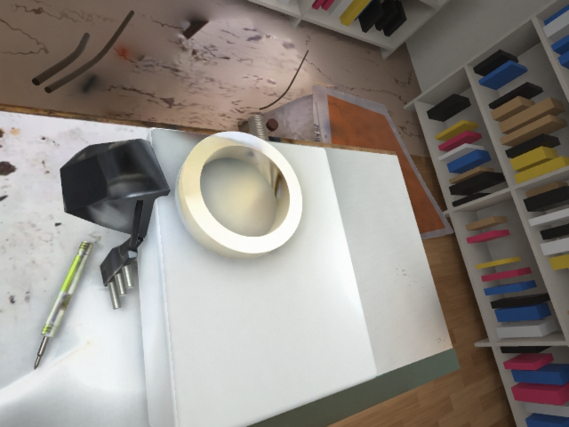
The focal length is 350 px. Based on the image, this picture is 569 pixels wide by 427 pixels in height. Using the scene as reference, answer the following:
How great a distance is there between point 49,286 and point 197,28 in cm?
150.5

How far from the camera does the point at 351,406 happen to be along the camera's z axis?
417mm

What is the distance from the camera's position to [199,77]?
1447 millimetres

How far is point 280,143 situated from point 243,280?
14.2cm

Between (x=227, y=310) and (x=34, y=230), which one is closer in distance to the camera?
(x=227, y=310)

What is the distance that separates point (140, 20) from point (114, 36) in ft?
1.41

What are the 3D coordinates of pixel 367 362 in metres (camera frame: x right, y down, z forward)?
(0.074, 0.133, 0.314)

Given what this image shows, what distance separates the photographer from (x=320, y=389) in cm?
28.2

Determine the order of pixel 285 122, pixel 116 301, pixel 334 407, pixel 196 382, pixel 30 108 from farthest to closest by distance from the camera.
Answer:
1. pixel 285 122
2. pixel 334 407
3. pixel 30 108
4. pixel 116 301
5. pixel 196 382

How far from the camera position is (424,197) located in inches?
48.29

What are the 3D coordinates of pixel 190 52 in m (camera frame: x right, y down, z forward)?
(-0.391, -0.669, 1.464)

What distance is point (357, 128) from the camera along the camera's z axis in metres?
1.23

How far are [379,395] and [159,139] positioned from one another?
39.6cm

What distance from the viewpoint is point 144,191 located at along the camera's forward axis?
258 millimetres

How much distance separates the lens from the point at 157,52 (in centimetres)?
138.1

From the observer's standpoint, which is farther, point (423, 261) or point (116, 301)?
point (423, 261)

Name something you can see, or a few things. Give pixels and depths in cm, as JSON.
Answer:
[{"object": "yellow-green screwdriver", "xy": [49, 331], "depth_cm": 28.7}]

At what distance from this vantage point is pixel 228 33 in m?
1.61
